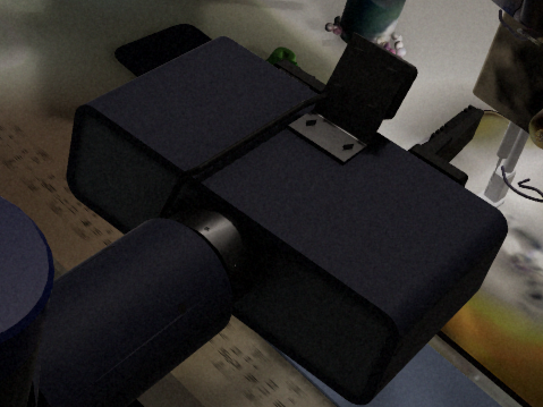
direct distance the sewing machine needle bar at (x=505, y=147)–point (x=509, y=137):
0.8 cm.
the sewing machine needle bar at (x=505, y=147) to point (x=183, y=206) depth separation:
21.7 cm.
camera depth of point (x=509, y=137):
60.7 cm.
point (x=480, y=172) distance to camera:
67.7 cm.
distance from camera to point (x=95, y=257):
35.4 cm.
